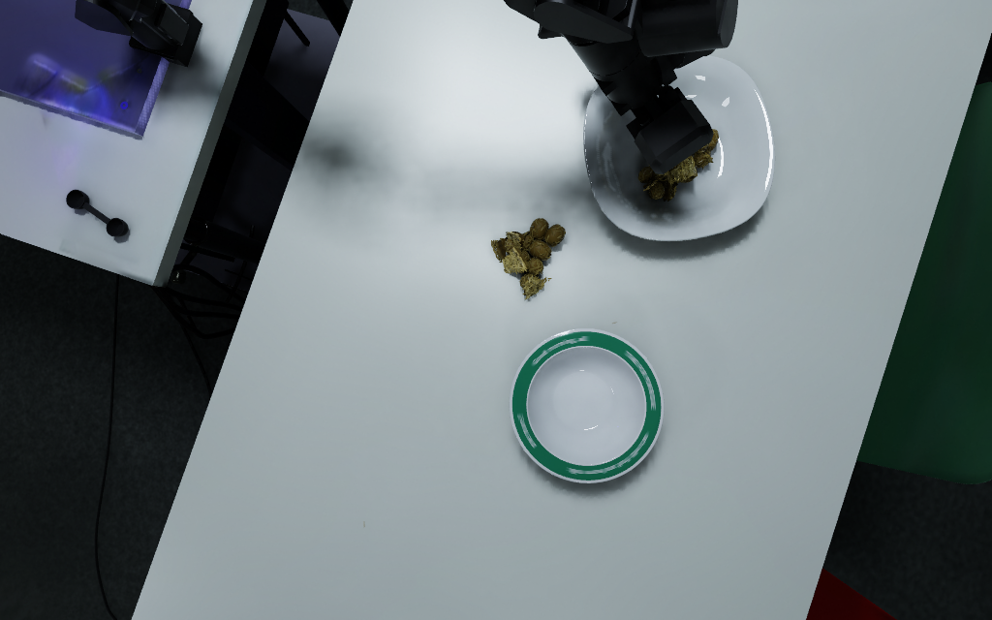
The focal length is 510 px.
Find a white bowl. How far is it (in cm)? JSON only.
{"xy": [606, 393], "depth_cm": 60.1}
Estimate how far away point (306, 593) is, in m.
0.617
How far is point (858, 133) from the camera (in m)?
0.602
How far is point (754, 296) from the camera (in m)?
0.599
